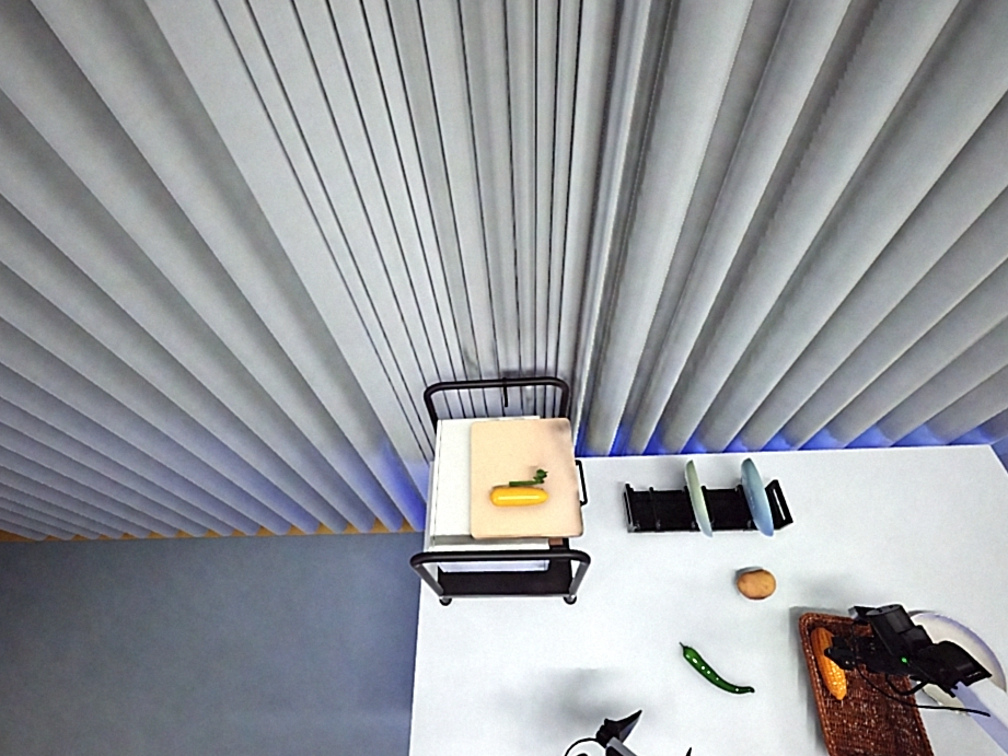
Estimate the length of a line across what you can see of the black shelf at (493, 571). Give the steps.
True span ≈ 33.0 cm
Edge pixels: (415, 572), (586, 571)
Span in the image = √((586 − 415)² + (572 − 571)²) = 171 px
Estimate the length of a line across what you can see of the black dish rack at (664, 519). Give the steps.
True span ≈ 11.6 cm
Edge pixels: (661, 490), (661, 532)
Span in the image = 532 − 490 = 42 px
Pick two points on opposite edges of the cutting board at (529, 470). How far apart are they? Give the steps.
True span ≈ 27.3 cm
Edge pixels: (529, 419), (529, 538)
Span in the image = 538 − 419 = 119 px
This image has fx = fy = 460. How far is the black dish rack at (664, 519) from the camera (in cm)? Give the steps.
Distance from the camera = focal length × true span ÷ span in the image = 460 × 11.6 ÷ 42 = 127.0 cm
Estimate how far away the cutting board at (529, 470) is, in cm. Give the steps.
Distance from the camera = focal length × true span ÷ span in the image = 460 × 27.3 ÷ 119 = 105.5 cm
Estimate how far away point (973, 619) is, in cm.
107.3
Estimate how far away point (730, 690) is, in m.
1.030
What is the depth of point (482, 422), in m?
1.107
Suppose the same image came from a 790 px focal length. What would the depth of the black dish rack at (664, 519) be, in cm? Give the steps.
Distance from the camera = focal length × true span ÷ span in the image = 790 × 11.6 ÷ 42 = 218.2 cm
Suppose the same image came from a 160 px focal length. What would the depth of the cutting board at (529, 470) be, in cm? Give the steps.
Distance from the camera = focal length × true span ÷ span in the image = 160 × 27.3 ÷ 119 = 36.7 cm
